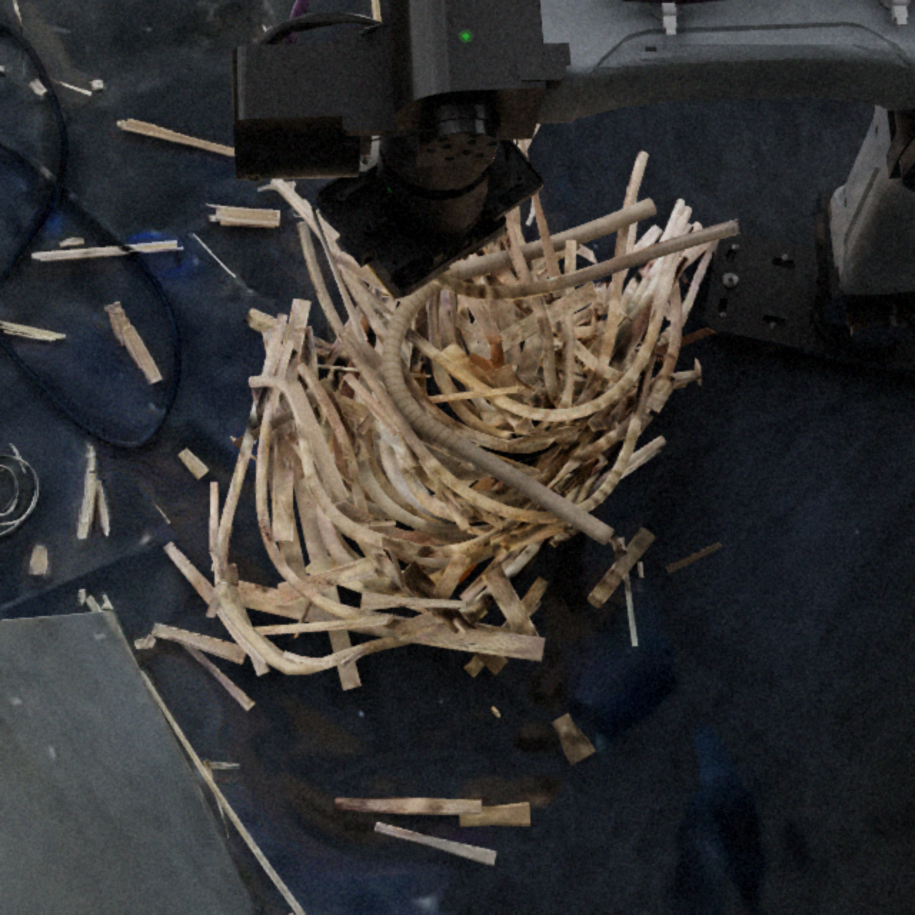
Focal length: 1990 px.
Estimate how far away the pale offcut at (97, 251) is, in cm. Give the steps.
True size ≈ 9.5 cm
Endpoints: (31, 257), (177, 245)
Size in the image = sqrt((177 - 31)^2 + (257 - 245)^2) = 146 px
Depth = focal length * true size / size in the image = 1990 * 9.5 / 146 = 129.5 cm
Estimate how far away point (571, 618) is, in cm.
127.4
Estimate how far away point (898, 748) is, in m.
1.265
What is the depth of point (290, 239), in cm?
132.3
